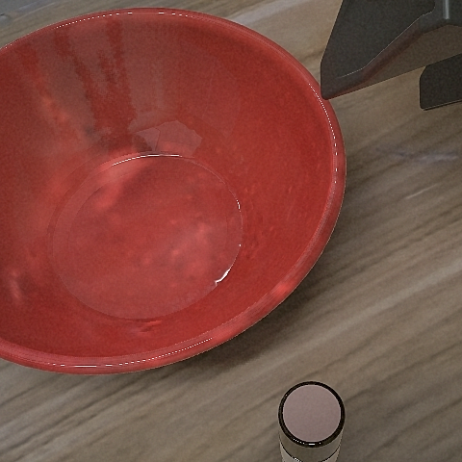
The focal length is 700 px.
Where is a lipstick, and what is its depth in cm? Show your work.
Position in the image: (304, 409)
Edges: (278, 421), (344, 421)
Span in the image = 344 - 278 = 66 px
Actual span ≈ 1.7 cm
Distance = focal length * actual span / span in the image = 700 * 1.7 / 66 = 18.0 cm
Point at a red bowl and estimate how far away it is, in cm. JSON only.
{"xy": [119, 179], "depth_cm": 31.5}
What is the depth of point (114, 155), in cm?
31.8
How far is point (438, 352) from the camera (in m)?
0.274
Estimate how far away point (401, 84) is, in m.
0.348
